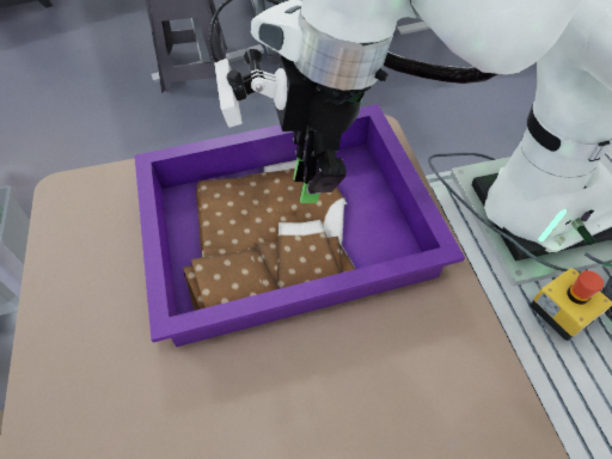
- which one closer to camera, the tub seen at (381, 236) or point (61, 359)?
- point (61, 359)
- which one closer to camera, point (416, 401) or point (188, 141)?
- point (416, 401)
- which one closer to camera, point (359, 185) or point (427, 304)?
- point (427, 304)
